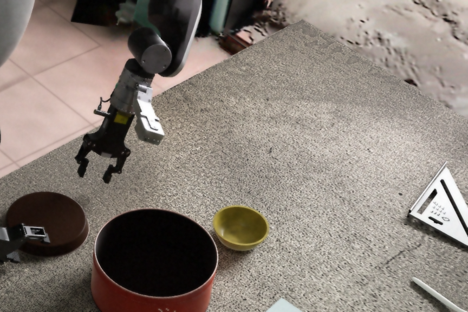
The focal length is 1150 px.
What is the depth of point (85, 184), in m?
2.171
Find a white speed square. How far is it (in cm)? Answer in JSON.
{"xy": [449, 218], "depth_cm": 221.6}
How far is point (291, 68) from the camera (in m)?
2.543
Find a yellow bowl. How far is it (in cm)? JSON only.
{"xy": [244, 224], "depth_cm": 213.5}
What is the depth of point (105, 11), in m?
3.837
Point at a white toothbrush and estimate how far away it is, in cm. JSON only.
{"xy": [452, 305], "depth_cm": 203.8}
